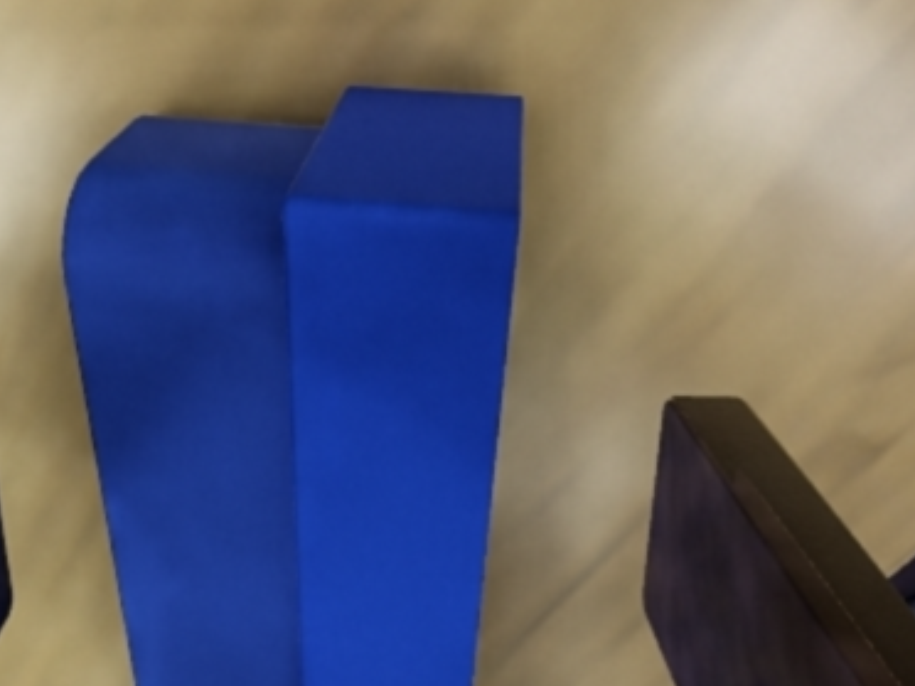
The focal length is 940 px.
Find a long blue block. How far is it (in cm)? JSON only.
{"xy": [220, 281], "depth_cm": 8.1}
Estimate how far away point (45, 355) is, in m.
0.119
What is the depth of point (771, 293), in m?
0.117
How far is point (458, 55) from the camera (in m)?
0.101
